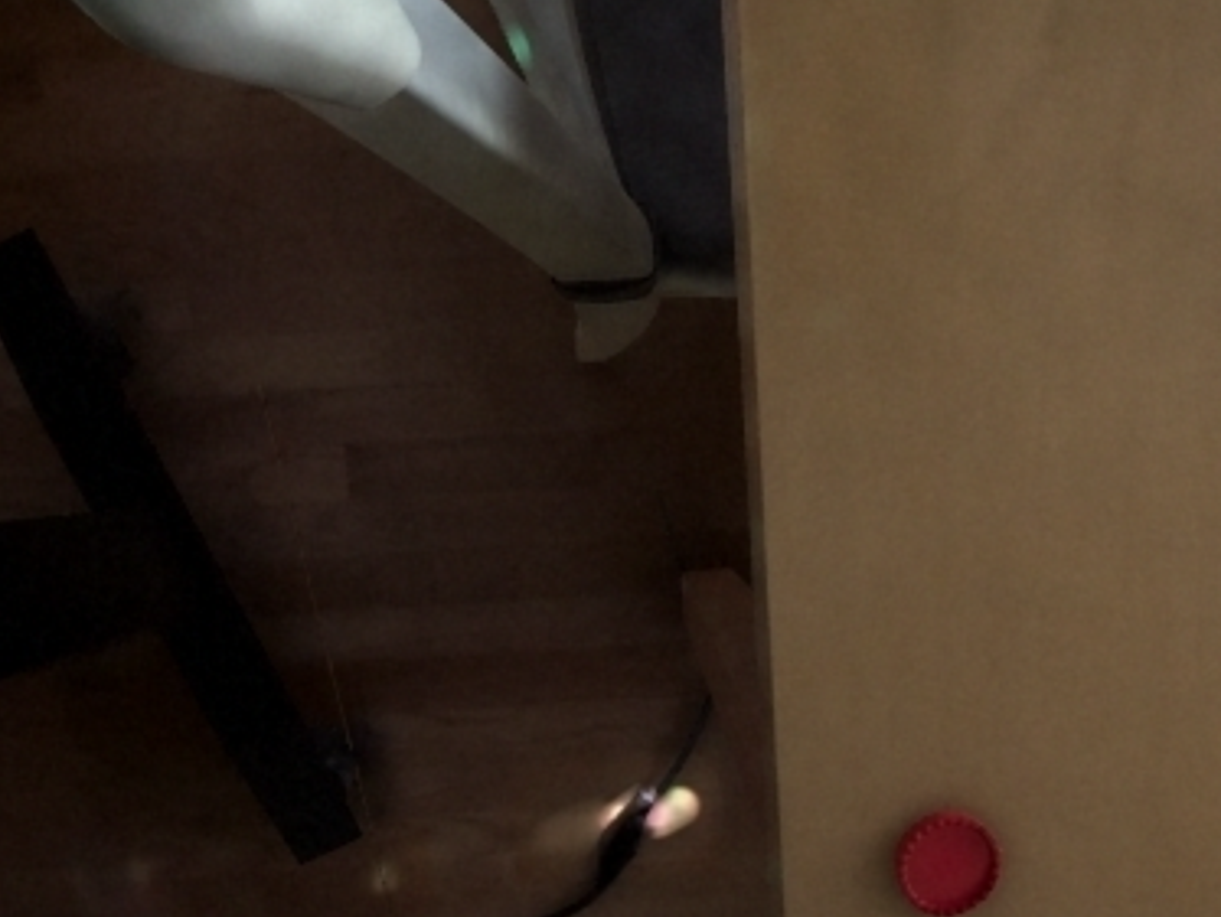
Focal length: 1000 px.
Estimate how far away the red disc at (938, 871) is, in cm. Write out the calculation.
Physical size ~ 3.3 cm
Edges: (910, 900), (985, 825)
Size in pixels = sqrt((985 - 910)**2 + (900 - 825)**2) = 106 px
Distance from the camera = focal length * physical size / size in pixels = 1000 * 3.3 / 106 = 31.1 cm
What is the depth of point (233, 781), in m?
1.07
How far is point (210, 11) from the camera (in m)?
0.14
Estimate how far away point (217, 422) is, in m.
1.02
